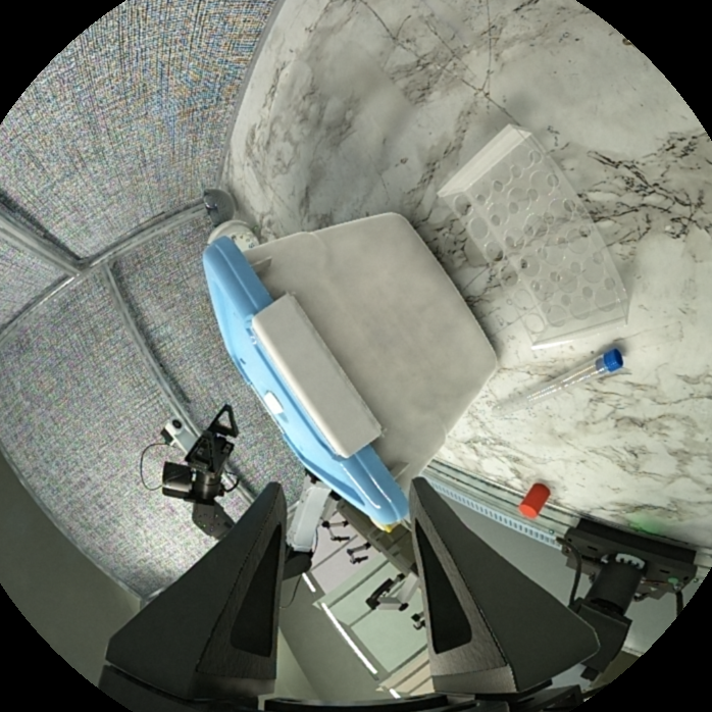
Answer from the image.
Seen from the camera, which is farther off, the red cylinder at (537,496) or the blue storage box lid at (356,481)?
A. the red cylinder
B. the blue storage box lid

A

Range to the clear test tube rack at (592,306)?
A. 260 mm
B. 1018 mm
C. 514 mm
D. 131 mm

D

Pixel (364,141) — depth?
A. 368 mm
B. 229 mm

B

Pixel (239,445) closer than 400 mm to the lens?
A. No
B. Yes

A

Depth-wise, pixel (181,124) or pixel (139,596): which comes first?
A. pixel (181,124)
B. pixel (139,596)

A

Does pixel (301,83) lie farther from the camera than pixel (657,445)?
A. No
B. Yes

B

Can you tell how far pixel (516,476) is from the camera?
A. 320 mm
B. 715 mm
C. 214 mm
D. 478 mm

A

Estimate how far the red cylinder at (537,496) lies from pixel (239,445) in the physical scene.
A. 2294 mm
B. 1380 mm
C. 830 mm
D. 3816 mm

C

